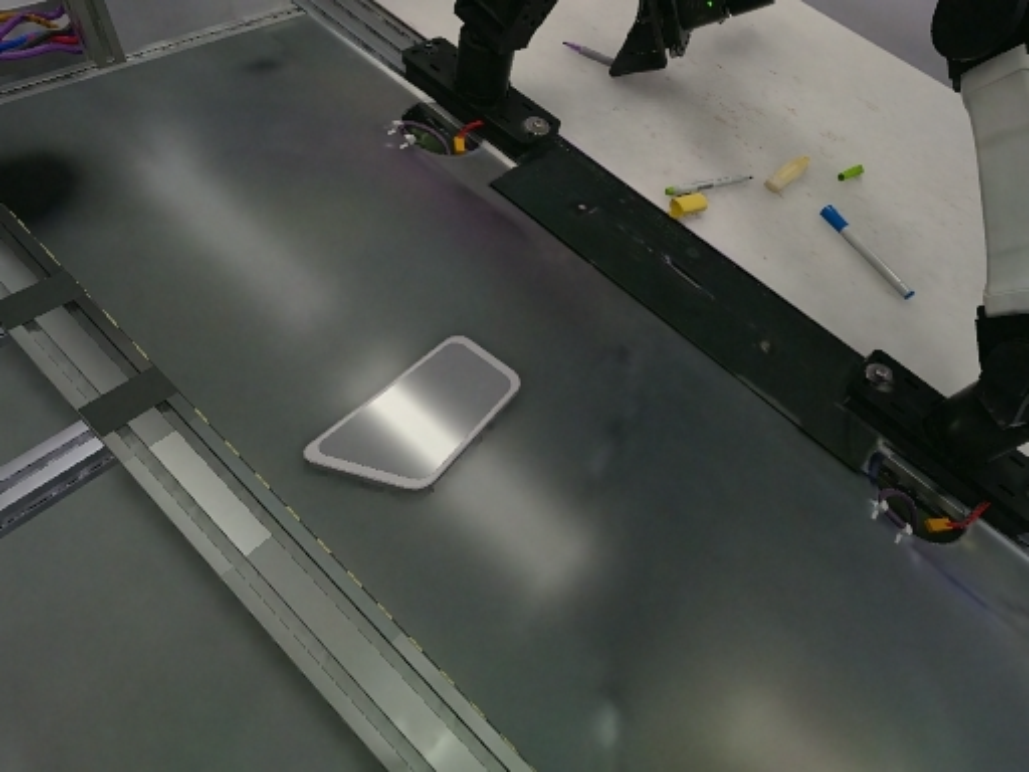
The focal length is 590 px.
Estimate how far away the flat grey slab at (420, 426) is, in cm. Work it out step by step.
Actual span ~ 15.7 cm
Edges: (353, 478), (503, 364)
Apparent span = sqrt((503 - 353)**2 + (478 - 364)**2) = 188 px
Depth = focal length * actual span / apparent span = 590 * 15.7 / 188 = 49.3 cm
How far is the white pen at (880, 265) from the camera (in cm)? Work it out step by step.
Actual span ~ 11.1 cm
Edges: (844, 229), (912, 297)
Apparent span = sqrt((912 - 844)**2 + (297 - 229)**2) = 96 px
Depth = focal length * actual span / apparent span = 590 * 11.1 / 96 = 68.2 cm
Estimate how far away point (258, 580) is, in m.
0.398
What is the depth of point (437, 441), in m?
0.455
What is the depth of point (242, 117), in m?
0.620
